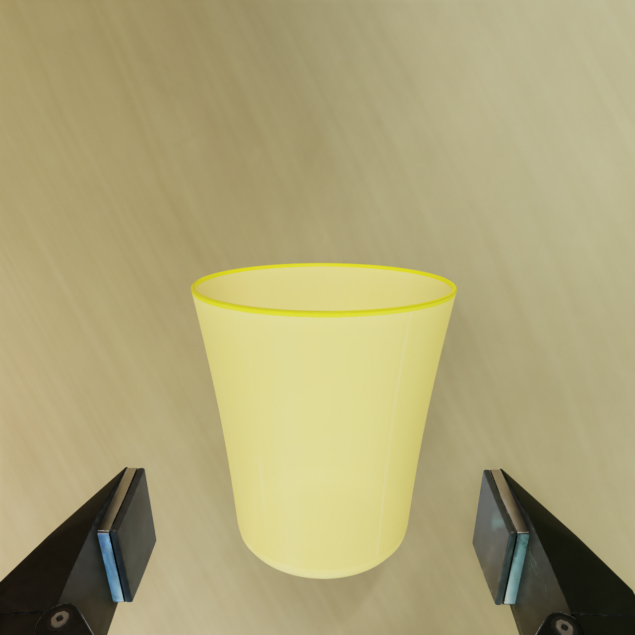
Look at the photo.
how far do the fingers have to go forward to get to point column 483, row 246
[a] 1 inch [b] 2 inches
Answer: b
lateral/vertical alignment correction for point column 140, row 320
[a] left: 3 inches, up: 0 inches [b] right: 3 inches, up: 0 inches
Answer: a
Should you shift left or right to be lined up with point column 483, row 246?
[a] right [b] left
Answer: a
I'm trying to aim at point column 511, row 322 — tell me the sideways and up/down shift.
[a] right: 3 inches, up: 1 inch [b] left: 3 inches, up: 1 inch [c] left: 3 inches, down: 1 inch [d] right: 3 inches, down: 1 inch
Answer: a
